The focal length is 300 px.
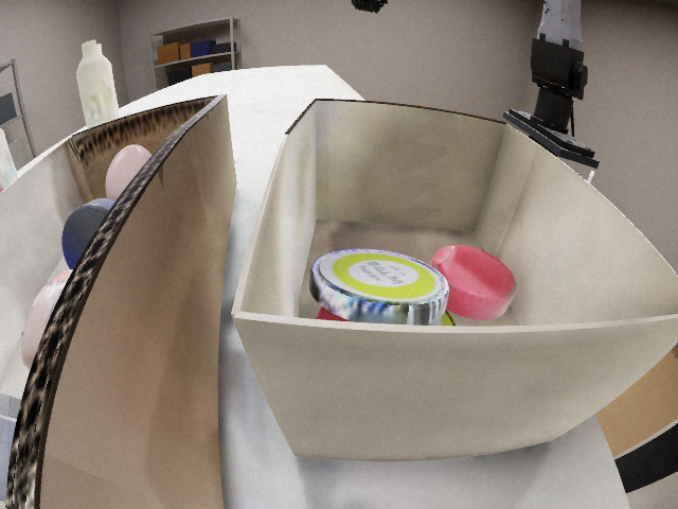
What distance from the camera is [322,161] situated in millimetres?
124

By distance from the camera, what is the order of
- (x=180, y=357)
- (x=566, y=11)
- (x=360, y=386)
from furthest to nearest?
(x=566, y=11) → (x=180, y=357) → (x=360, y=386)

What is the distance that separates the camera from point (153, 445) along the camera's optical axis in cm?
3.2

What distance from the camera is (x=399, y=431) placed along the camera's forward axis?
0.145 ft

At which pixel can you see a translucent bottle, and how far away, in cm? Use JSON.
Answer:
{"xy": [94, 104], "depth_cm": 32.5}

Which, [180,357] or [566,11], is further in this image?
[566,11]

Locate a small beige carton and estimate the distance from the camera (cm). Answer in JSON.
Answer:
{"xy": [486, 378], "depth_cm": 3.1}

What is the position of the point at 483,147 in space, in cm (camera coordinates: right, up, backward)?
(6.3, 4.7, -11.3)

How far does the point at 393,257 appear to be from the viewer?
9.9cm

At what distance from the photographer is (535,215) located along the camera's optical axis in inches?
3.47

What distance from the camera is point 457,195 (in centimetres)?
12.9

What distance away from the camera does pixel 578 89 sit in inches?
11.01

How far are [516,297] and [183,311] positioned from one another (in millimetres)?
111

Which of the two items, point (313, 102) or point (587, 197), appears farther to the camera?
point (313, 102)

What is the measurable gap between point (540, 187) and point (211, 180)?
12.0 cm

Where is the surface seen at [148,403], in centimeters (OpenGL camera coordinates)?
(-3.0, -2.3, -3.5)

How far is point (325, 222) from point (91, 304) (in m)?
0.120

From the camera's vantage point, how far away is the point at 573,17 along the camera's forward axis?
0.215 metres

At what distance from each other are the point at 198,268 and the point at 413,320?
0.060 metres
